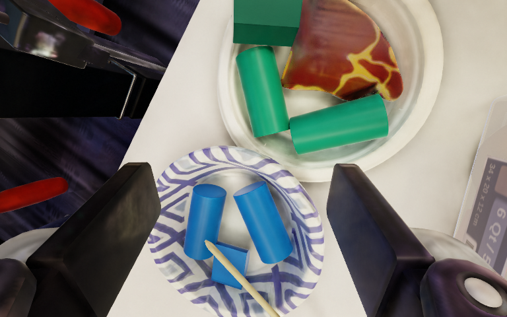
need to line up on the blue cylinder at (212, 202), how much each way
You'd go 1.2 inches to the left and 2.8 inches down.
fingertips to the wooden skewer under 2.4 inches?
No
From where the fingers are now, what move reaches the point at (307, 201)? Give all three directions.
The move is 1.6 inches to the right, 2.1 inches down and 2.1 inches forward.
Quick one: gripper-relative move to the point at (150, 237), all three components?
3.3 inches to the left, 4.2 inches down and 2.8 inches forward to reach the point at (150, 237).
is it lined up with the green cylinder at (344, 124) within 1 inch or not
No
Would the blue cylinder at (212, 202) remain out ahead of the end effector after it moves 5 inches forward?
No
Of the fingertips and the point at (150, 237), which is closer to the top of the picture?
The fingertips are closer to the top edge than the point at (150, 237).
